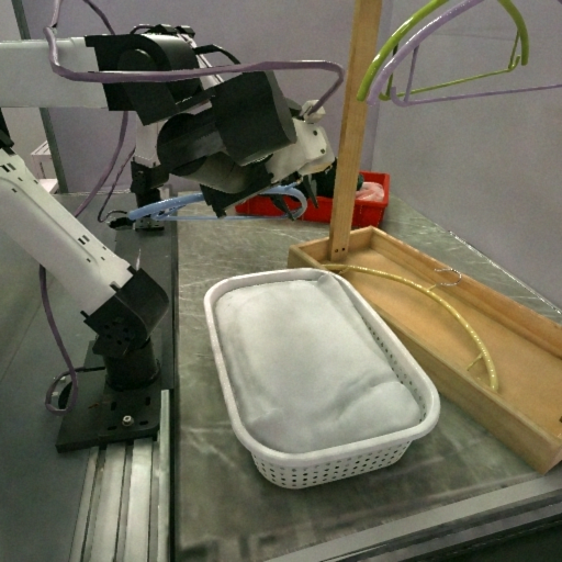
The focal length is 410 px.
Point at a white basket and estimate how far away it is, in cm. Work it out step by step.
Position in the image: (401, 352)
Edges: (222, 394), (406, 348)
Span in the image = √((406 − 222)² + (394 − 348)²) = 190 px
Real span ≈ 24.1 cm
Depth = focal length × real span ÷ span in the image = 410 × 24.1 ÷ 190 = 52.0 cm
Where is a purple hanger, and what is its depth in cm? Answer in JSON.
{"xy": [413, 41], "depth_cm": 43.3}
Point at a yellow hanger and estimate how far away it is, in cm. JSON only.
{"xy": [461, 322], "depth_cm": 66.8}
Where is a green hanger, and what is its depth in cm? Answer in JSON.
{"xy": [414, 18], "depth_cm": 45.9}
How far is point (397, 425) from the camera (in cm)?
42.9
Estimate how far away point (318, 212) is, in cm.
109.3
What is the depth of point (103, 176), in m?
0.59
